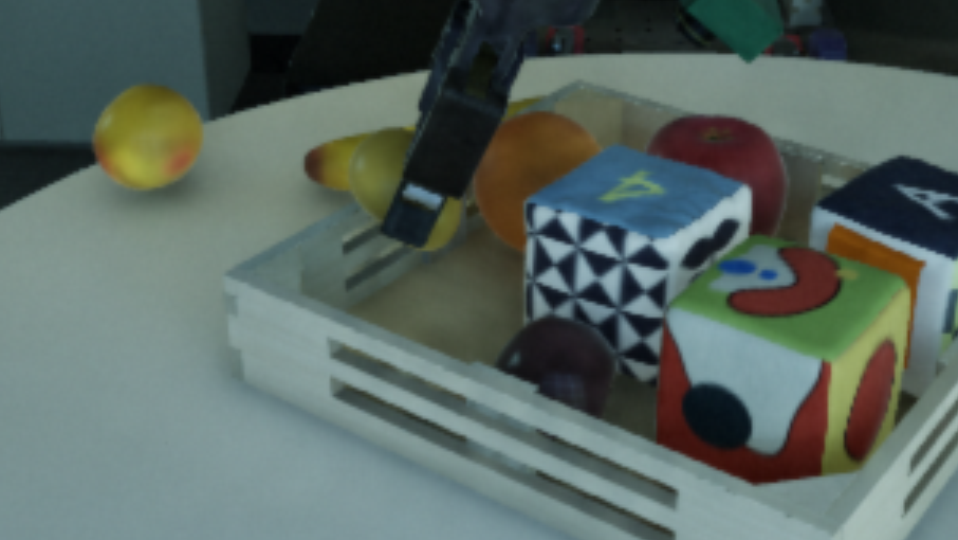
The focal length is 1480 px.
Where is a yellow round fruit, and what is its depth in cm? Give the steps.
Position in the image: (128, 131)
Edges: (109, 177), (187, 100)
Span in pixels = sqrt((187 - 109)**2 + (177 - 100)**2) = 110 px
True span ~ 6.0 cm
Distance = focal length * true span / span in pixels = 1480 * 6.0 / 110 = 80.7 cm
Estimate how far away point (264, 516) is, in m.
0.598
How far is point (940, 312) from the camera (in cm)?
64.7
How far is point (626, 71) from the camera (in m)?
1.025
